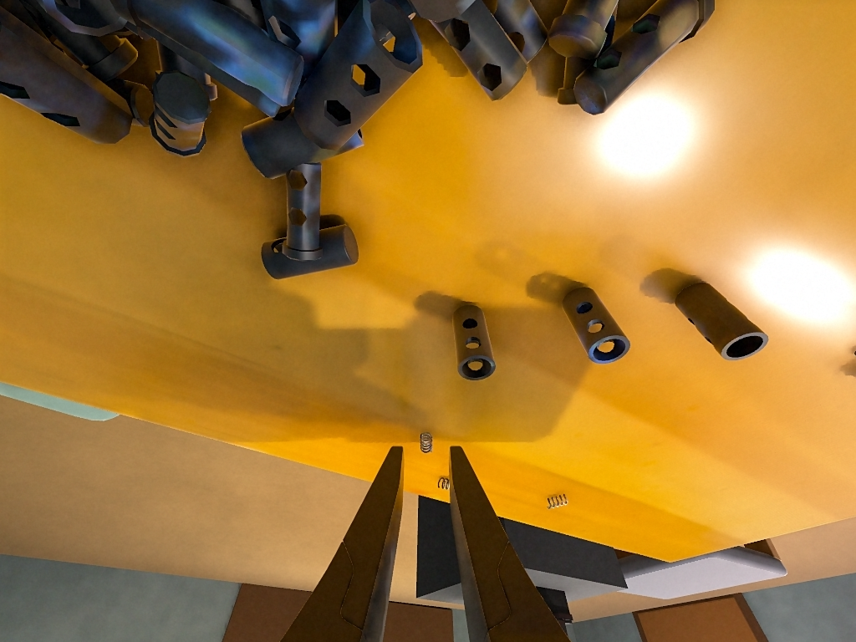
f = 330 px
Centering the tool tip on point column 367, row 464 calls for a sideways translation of 0.026 metres to the left.
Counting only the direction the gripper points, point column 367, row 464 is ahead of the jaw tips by 0.013 metres.
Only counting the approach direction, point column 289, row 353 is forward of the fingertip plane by 0.005 metres.
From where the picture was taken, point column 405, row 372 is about 0.104 metres away.
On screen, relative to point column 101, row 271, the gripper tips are lower.
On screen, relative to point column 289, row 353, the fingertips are lower.
